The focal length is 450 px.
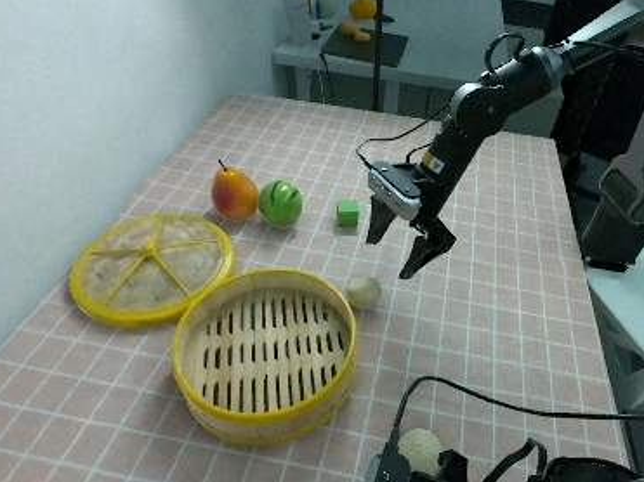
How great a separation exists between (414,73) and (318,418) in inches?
43.35

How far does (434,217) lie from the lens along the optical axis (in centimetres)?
57.8

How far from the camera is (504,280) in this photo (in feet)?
2.275

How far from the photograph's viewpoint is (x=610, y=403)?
1.738 feet

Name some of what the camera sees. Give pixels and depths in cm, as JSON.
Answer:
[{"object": "steamer basket", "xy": [183, 364], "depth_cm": 57.6}, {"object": "orange toy pear", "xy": [228, 195], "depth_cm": 76.6}, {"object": "green toy watermelon", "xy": [275, 203], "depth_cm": 74.7}, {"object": "woven steamer lid", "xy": [117, 286], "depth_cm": 67.1}]

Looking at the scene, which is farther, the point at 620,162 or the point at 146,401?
the point at 620,162

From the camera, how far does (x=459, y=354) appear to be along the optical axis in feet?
1.958

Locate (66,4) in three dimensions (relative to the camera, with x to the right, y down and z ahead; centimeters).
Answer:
(-32.8, -31.3, 68.1)

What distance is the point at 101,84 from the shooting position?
0.763 m

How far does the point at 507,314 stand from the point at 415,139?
19.90 inches

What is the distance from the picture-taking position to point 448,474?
36.2 cm

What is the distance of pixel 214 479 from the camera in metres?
0.502

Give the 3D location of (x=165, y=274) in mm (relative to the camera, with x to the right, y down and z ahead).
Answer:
(-214, 50, 688)

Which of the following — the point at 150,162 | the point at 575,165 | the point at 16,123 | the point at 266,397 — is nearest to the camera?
the point at 266,397

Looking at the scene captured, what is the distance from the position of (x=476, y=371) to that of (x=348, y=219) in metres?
0.340

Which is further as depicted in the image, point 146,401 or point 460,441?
point 146,401

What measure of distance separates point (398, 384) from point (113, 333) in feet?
1.264

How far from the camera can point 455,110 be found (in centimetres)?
52.0
